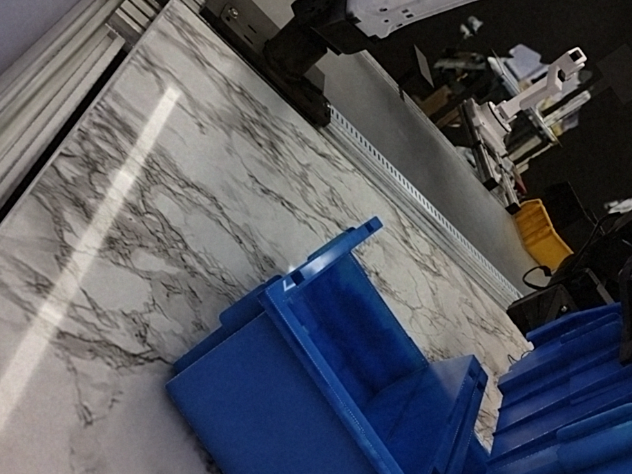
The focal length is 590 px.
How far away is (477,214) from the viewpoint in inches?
49.06

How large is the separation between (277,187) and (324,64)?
1.488ft

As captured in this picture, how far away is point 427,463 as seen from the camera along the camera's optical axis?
34.6cm

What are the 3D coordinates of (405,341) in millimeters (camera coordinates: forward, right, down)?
(537, 83, 96)

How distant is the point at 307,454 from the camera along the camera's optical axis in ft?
1.11

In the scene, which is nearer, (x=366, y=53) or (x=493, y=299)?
(x=493, y=299)

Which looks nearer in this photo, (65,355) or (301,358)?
(301,358)

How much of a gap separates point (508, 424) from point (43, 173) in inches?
14.07

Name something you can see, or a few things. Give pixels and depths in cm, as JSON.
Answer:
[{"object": "blue bin", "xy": [320, 364], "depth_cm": 31.4}]

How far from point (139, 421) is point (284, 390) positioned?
0.09 metres

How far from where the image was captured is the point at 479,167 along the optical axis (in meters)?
1.50

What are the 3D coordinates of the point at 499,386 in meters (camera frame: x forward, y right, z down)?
(0.442, 0.139, 0.113)

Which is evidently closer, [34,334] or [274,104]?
[34,334]

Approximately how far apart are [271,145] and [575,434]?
467 mm

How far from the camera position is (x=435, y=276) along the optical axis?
0.85m

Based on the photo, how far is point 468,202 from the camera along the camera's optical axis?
4.077 ft

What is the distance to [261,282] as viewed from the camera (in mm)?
517

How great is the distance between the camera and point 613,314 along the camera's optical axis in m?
0.41
